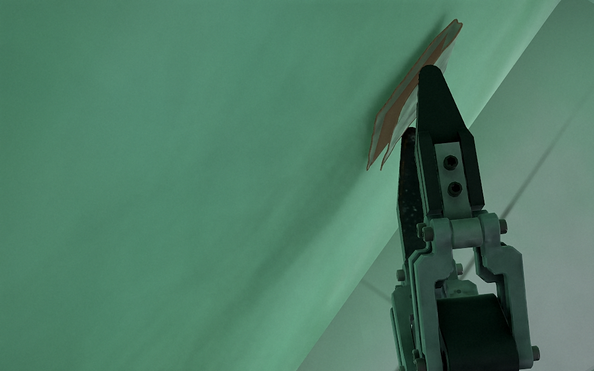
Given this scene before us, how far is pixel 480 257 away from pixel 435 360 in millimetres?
41

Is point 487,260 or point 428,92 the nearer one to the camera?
point 487,260

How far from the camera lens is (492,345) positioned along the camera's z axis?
0.33 meters

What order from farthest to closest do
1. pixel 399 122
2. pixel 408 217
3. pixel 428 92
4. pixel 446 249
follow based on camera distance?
pixel 408 217 > pixel 399 122 > pixel 428 92 > pixel 446 249

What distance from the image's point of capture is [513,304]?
335 millimetres

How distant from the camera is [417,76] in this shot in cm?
38.3

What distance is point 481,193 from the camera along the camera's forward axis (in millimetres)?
348

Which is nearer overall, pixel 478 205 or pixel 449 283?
pixel 478 205

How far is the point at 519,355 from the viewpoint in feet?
1.09

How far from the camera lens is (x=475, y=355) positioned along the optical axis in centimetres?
33.1

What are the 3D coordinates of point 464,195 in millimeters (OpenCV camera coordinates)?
(60, 3, 348)

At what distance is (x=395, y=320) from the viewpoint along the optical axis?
1.354 feet

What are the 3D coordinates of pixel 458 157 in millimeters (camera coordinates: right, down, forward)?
(58, -10, 352)

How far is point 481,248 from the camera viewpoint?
0.34 meters

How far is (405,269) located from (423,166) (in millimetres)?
83

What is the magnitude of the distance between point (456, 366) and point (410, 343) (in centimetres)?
7.5

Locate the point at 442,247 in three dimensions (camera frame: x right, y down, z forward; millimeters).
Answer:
(50, 21, 334)

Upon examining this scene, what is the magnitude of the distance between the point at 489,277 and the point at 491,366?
0.03 meters

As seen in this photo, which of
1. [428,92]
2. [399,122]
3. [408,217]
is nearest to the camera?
[428,92]

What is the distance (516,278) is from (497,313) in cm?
1.8

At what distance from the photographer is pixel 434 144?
35.9 cm

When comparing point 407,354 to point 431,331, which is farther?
point 407,354

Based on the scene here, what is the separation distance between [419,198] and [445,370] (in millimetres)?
107
